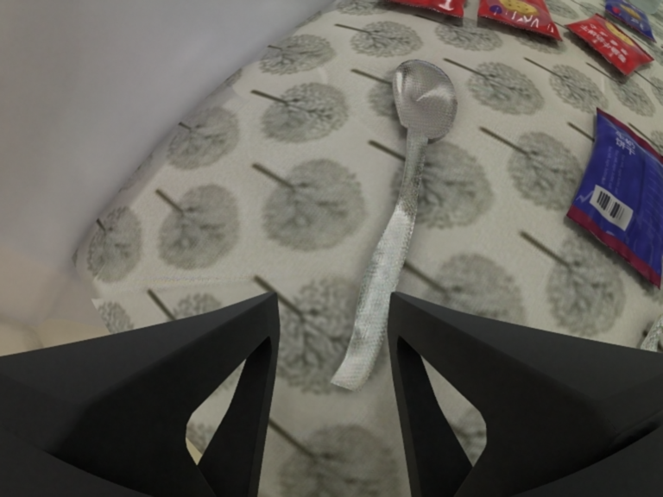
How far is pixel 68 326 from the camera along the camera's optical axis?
23.2 centimetres

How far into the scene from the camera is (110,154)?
165 millimetres

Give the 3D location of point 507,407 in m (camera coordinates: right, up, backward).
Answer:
(0.020, -0.018, -0.029)

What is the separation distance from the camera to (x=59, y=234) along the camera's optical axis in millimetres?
159

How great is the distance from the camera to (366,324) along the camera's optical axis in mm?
121

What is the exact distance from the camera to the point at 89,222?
0.572 ft

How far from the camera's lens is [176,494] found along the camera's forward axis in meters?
0.027

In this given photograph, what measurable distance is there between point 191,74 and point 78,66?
0.259ft

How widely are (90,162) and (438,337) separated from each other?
0.707 ft

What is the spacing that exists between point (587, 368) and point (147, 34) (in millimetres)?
231

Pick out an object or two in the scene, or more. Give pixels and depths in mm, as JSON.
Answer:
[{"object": "metal spoon", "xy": [438, 103], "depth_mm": 155}]

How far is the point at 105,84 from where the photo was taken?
0.452ft

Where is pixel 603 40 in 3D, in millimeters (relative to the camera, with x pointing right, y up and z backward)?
(223, 171, -146)

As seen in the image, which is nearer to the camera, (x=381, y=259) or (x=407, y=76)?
(x=381, y=259)

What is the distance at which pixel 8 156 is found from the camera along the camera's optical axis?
0.354 ft

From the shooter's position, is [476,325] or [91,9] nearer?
[476,325]

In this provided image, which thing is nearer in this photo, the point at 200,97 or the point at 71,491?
the point at 71,491

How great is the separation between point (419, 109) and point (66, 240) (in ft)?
0.797
